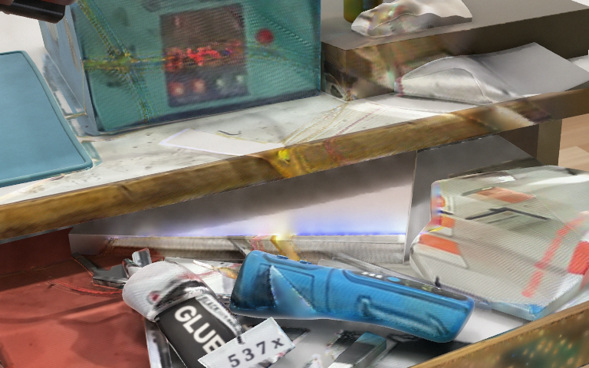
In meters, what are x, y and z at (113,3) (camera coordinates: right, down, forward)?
(-0.107, -0.106, 0.523)

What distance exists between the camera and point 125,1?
0.53 m

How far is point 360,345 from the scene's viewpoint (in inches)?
16.81

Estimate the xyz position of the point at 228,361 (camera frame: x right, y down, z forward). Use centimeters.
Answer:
(-3.0, 8.1, 40.8)

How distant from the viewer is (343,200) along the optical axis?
0.54 m

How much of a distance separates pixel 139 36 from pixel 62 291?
6.33 inches

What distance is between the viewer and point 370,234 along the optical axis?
1.645 ft

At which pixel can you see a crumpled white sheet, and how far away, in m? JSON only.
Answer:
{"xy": [534, 64], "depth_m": 0.603}

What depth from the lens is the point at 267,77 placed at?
57.9 cm

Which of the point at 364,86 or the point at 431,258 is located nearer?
the point at 431,258

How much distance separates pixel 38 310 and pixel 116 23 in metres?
0.17

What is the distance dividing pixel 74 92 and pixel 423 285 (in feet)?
1.00

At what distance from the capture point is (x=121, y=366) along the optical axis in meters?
0.42

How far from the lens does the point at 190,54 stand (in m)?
0.55

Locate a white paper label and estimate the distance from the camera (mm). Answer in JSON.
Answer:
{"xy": [257, 343], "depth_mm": 418}

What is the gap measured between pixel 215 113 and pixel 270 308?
0.18 m

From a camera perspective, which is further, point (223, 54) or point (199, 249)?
point (223, 54)

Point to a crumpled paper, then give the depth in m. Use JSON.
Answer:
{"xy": [402, 16], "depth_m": 0.593}

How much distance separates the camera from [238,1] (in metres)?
0.55

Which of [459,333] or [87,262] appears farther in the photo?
[87,262]
